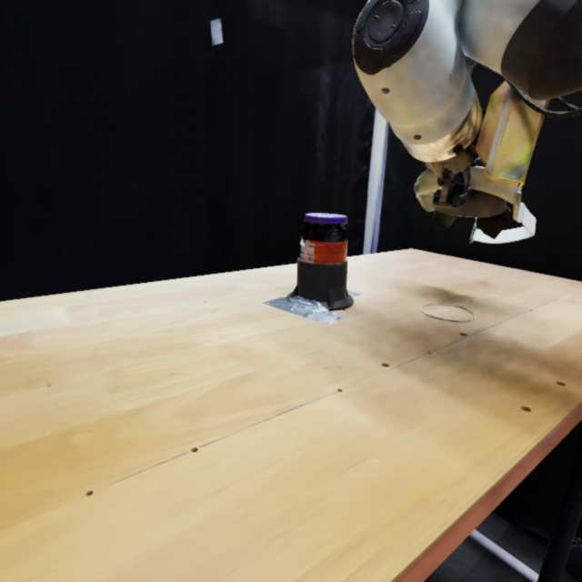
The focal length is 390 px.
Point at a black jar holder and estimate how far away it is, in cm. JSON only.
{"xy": [316, 283], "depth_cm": 58.2}
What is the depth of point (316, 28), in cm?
104.6
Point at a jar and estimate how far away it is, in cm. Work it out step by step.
Location: (332, 245)
Opposite edges: (301, 241), (347, 244)
Size in pixels = √((347 − 301)² + (244 − 241)²) = 46 px
Actual size ≈ 7.0 cm
Depth = focal length × actual size / size in pixels = 390 × 7.0 / 46 = 59.3 cm
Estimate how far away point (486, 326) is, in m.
0.547
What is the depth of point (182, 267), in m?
0.958
